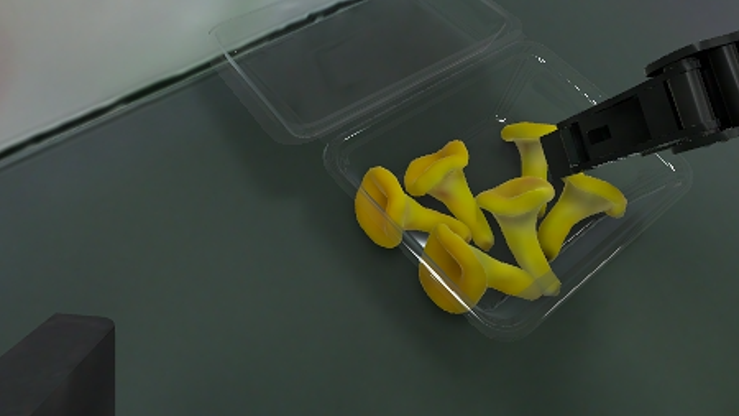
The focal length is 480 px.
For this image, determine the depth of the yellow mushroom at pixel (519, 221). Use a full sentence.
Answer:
Along the camera's viewing axis, the yellow mushroom at pixel (519, 221) is 9.7 inches out.
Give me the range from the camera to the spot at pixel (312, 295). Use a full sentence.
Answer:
The distance from the camera to the spot at pixel (312, 295) is 9.6 inches.
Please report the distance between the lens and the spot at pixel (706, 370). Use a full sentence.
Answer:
Along the camera's viewing axis, the spot at pixel (706, 370) is 9.8 inches out.
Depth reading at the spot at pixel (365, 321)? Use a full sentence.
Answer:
Along the camera's viewing axis, the spot at pixel (365, 321) is 9.4 inches out.
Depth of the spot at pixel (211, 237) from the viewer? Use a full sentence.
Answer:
The estimated depth of the spot at pixel (211, 237) from the camera is 9.9 inches.
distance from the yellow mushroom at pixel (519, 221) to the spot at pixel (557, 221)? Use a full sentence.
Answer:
A straight line from the yellow mushroom at pixel (519, 221) to the spot at pixel (557, 221) would be 1.2 inches long.
